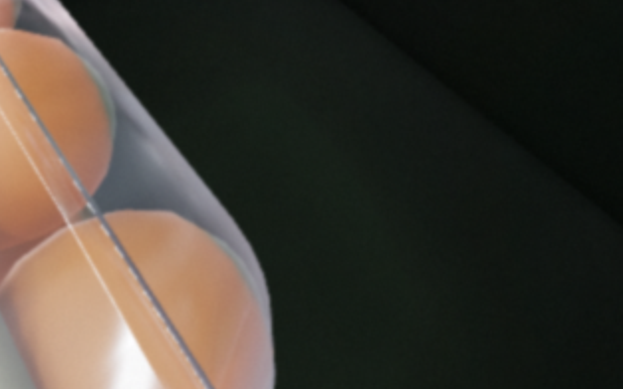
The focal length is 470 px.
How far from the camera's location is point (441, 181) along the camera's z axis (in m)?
0.312

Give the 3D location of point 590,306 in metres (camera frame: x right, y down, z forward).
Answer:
(0.122, 0.046, 0.309)

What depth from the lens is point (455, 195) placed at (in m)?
0.311

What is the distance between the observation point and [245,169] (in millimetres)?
250

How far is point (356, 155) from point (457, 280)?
0.075m

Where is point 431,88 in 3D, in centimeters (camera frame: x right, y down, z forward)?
(7.3, -7.8, 35.9)

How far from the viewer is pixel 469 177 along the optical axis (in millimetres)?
324

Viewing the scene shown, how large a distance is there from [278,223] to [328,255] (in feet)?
0.086

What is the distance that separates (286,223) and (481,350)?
0.096 m

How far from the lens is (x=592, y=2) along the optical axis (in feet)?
0.986

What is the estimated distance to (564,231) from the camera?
0.334m

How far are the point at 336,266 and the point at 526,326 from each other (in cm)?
9.2

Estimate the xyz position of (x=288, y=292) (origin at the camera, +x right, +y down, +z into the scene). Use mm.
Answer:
(-15, 40, 228)

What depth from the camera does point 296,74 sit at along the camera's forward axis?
30.7 cm

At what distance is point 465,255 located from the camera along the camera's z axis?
0.950 feet

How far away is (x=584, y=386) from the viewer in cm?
28.0
